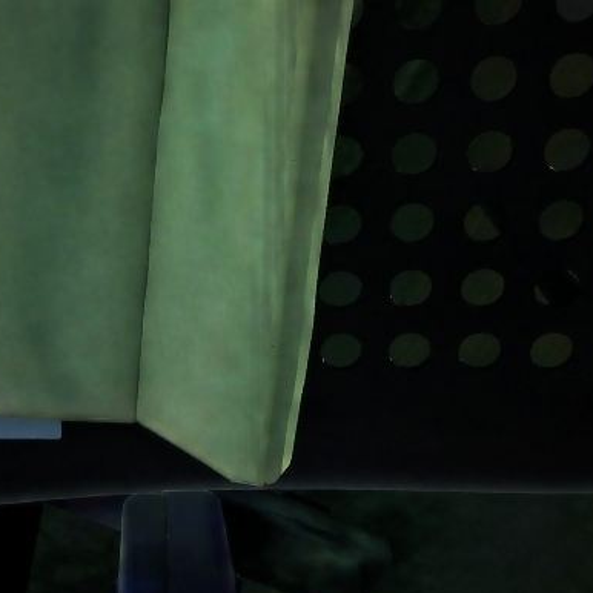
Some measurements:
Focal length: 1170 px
Q1. Should you shift left or right to be lined up with point (x=543, y=71)? Reply in plain English.
A1. From what I can see, right.

Q2. Along the approach axis, how far is point (x=543, y=71) ahead of the jaws? Reply in plain English.
A2. Looks like 21.0 centimetres.

Q3. Does pointing the jaws straight at point (x=543, y=71) require an upward or a downward shift in the gripper camera image? Reply in plain English.
A3. Up, toward point (x=543, y=71).

